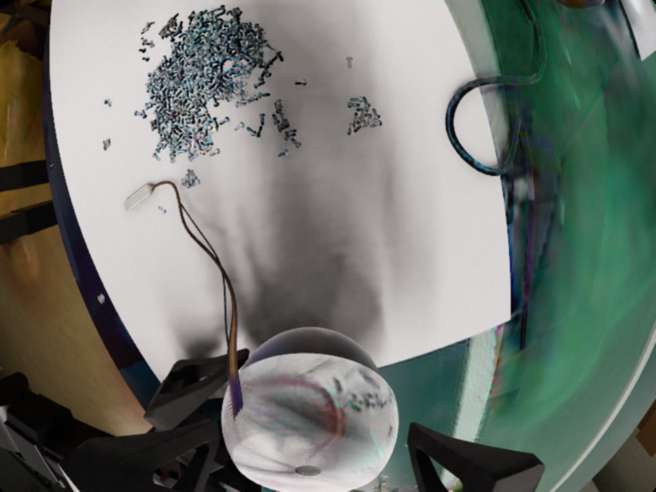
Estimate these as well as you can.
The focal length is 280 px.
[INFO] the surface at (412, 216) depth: 18 cm
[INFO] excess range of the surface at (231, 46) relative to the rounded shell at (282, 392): 3 cm
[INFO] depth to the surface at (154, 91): 15 cm
